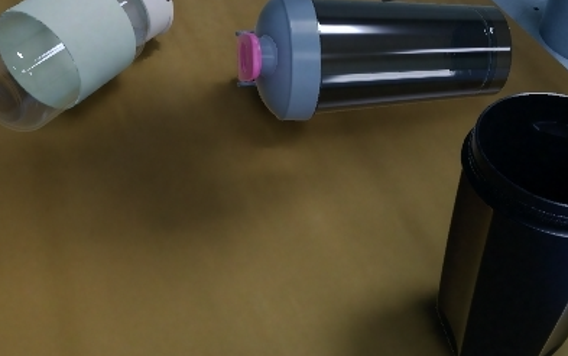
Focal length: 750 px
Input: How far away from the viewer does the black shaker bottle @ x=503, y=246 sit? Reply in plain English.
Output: Estimated at 13.0 inches.
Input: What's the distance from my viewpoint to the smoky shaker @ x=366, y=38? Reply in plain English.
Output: I'd say 20.3 inches.
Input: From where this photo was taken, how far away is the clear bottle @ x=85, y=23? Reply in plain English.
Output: I'd estimate 20.8 inches.
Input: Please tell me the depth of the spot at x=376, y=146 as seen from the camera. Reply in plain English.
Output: About 21.5 inches.
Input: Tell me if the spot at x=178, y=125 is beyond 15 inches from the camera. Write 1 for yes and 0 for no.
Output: 1
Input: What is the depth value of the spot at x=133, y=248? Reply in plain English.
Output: Roughly 18.5 inches.
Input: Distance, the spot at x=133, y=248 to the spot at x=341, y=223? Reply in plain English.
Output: I'd say 5.2 inches.
